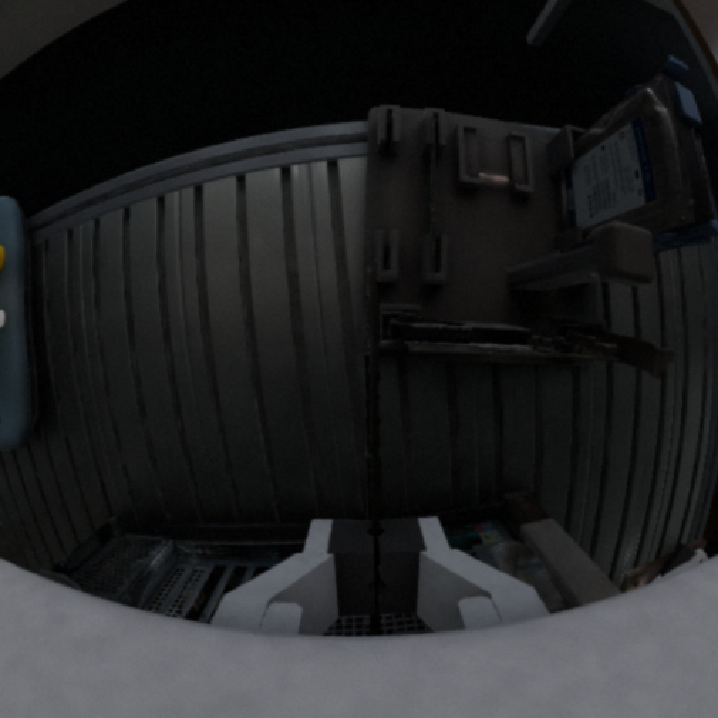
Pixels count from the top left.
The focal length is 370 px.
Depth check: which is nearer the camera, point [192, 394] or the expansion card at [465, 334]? expansion card at [465, 334]
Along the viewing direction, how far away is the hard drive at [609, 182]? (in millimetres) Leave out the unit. 198
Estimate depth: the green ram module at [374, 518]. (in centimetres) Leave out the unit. 7
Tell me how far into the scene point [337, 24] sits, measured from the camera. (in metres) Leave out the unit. 1.02
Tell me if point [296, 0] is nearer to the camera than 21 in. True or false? false
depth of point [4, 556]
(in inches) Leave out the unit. 13
